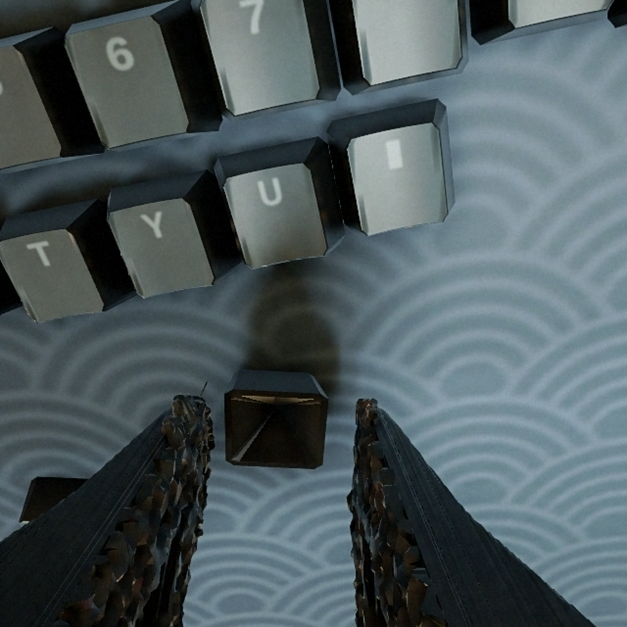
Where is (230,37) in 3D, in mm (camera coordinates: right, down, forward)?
(-10, -35, 76)

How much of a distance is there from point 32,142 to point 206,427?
50 millimetres

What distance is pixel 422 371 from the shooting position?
11.4cm

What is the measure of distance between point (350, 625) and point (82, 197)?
124mm

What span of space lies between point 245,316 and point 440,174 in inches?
1.69

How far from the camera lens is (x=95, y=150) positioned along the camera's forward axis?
9.1cm

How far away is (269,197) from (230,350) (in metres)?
0.04

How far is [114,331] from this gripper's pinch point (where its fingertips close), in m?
0.04

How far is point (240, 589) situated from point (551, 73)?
13.0 centimetres

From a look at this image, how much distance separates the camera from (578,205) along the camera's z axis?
0.10 meters

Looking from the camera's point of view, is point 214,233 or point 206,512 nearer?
point 214,233

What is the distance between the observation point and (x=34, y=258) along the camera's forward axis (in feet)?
0.30

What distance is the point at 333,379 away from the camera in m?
0.12

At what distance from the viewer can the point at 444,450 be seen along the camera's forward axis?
12.4cm

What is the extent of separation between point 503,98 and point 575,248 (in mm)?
29

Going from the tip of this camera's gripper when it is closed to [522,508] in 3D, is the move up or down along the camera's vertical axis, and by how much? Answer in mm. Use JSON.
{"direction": "down", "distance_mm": 23}

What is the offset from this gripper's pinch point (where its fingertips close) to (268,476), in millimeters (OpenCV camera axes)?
(-4, 15, 26)

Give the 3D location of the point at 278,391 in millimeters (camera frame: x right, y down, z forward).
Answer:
(-6, 13, 104)

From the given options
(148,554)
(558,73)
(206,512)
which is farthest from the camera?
(206,512)

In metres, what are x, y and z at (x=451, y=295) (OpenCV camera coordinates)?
(0.024, -0.003, 0.106)

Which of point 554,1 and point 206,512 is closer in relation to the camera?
point 554,1

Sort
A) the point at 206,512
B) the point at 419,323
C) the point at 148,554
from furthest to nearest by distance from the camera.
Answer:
the point at 206,512 → the point at 419,323 → the point at 148,554

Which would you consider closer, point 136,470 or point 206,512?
point 136,470

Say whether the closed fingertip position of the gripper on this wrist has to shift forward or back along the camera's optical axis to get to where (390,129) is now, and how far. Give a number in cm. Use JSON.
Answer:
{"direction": "back", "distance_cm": 2.0}

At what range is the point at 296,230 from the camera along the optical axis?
90 millimetres

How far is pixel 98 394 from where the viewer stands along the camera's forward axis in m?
0.12

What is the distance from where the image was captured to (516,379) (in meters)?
0.12
